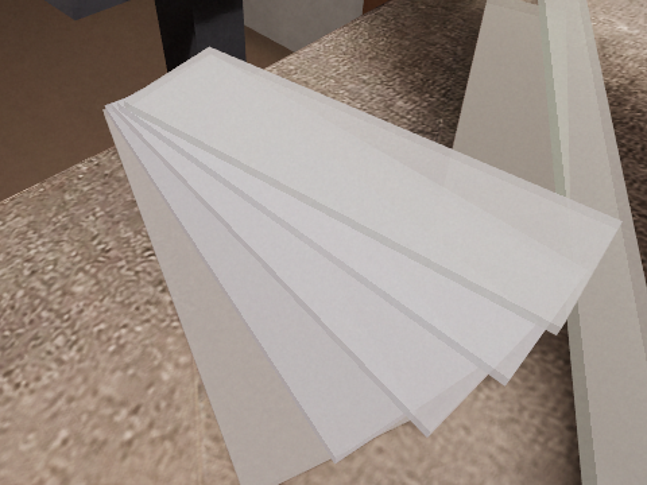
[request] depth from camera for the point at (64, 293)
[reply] 14.7cm
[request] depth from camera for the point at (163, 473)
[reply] 11.8cm
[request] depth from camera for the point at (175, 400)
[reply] 12.9cm
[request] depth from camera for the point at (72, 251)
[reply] 15.7cm
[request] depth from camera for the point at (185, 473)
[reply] 11.9cm
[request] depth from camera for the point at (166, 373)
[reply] 13.4cm
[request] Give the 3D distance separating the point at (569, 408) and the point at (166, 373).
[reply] 9.9cm
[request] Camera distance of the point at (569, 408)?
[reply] 13.4cm
